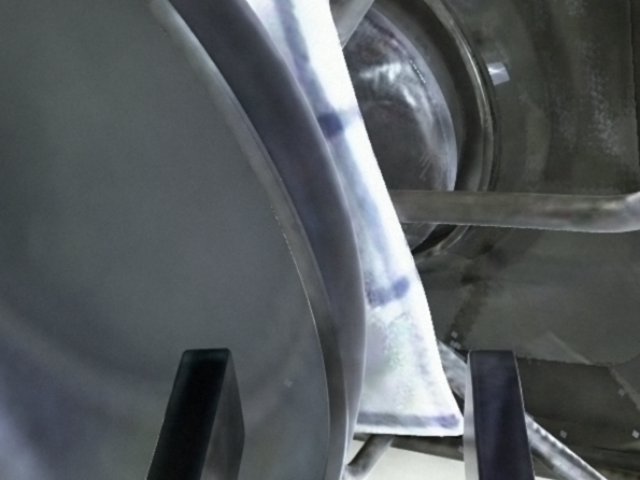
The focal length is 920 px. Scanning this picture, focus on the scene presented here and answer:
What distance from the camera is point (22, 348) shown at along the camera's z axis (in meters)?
0.290

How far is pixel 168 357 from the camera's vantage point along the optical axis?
258mm

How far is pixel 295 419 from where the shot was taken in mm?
228

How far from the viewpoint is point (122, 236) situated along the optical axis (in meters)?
0.240

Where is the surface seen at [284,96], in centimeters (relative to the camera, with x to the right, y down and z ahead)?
(-0.6, -2.4, 15.7)

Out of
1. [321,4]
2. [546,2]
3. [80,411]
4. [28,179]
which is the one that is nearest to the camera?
[321,4]

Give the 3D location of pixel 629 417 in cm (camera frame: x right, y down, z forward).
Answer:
(9.1, 5.2, 26.1)

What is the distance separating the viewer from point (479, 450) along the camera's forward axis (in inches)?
4.73

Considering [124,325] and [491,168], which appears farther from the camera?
[124,325]

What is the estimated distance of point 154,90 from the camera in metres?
0.207

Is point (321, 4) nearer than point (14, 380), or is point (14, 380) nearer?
point (321, 4)

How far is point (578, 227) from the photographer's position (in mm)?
177

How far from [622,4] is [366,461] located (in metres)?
0.150

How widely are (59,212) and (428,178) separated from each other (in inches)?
3.82

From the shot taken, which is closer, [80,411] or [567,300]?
[567,300]

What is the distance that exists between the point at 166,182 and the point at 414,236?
6.7cm

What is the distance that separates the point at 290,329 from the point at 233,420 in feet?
0.267

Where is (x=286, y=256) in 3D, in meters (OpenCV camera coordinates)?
(-0.008, 0.004, 0.212)

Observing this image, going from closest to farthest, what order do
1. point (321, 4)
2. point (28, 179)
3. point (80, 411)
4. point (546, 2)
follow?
point (321, 4), point (546, 2), point (28, 179), point (80, 411)

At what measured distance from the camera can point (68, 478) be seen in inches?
10.96

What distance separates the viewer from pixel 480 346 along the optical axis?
0.289 meters

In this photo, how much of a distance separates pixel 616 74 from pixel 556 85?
0.62 inches

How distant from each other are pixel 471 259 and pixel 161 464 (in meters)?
0.165
